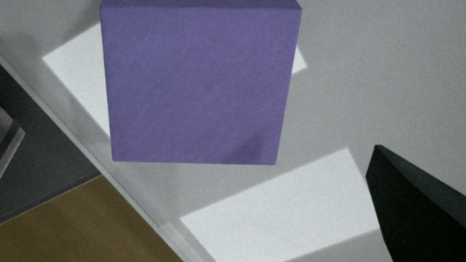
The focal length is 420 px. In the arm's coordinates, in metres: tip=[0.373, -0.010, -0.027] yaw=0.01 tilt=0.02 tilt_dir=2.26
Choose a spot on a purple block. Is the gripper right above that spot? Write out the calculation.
Purple block: at (192, 20)
Spot straight below the gripper: (172, 87)
Error right in the image ≈ 0.006 m
Error up in the image ≈ 0.023 m
Image right, in the arm's axes = (cos(yaw), sin(yaw)) = (cos(0.01), sin(0.01)) = (1.000, 0.010)
Image up, in the arm's axes = (-sin(yaw), cos(yaw)) = (-0.010, 1.000)
Move = error right · image right + error up · image up = 0.006 · (1.000, 0.010) + 0.023 · (-0.010, 1.000) = (0.006, 0.023) m
New position = tip + move = (0.373, -0.010) + (0.006, 0.023) = (0.379, 0.013) m
Length of the move = √(0.006² + 0.023²) = 0.024 m
Lined up (within 0.02 m)? 0.024 ≥ 0.02, so no
